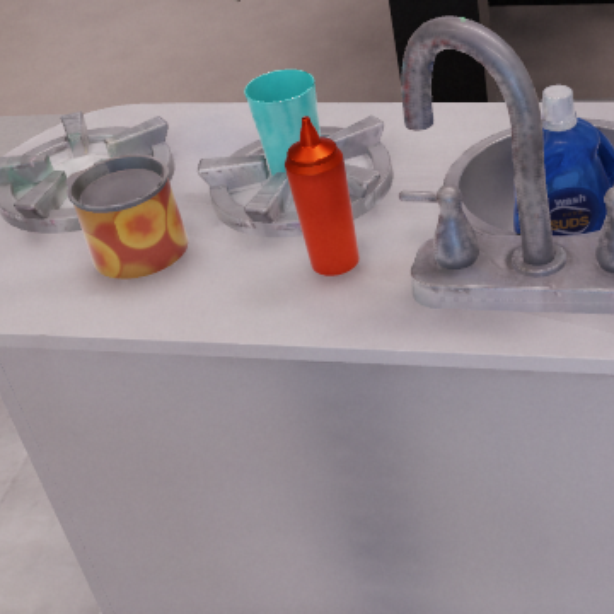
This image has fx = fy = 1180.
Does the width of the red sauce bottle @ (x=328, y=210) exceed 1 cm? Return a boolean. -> True
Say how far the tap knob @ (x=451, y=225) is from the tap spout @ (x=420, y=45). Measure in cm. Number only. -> 10.8
